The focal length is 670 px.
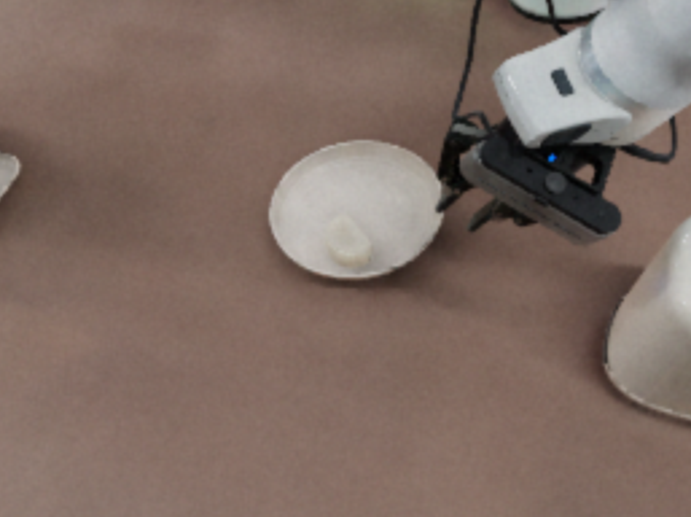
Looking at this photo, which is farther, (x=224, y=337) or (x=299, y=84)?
(x=299, y=84)

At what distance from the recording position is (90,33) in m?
1.10

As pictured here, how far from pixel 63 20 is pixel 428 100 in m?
0.64

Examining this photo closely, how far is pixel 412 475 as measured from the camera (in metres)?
0.68

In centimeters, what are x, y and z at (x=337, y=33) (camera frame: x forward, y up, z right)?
(104.3, 31.9, -2.9)

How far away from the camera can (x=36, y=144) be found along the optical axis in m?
0.96

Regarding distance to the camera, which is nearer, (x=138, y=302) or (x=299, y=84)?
(x=138, y=302)

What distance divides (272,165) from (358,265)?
20.5cm

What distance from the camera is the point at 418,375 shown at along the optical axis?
737 mm

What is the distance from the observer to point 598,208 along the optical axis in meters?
0.57

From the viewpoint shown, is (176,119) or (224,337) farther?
(176,119)

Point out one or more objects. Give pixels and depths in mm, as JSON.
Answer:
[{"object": "white tray", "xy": [4, 170], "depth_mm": 933}, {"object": "white plate", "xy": [326, 192], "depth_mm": 873}]

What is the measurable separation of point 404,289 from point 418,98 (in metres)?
0.29

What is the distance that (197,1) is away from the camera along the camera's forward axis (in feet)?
3.66

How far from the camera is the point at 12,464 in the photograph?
2.238 ft

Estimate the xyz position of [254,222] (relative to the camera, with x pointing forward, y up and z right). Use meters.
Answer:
(0.860, 0.044, -0.124)

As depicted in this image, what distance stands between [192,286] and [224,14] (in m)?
0.50

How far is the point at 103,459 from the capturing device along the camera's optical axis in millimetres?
686
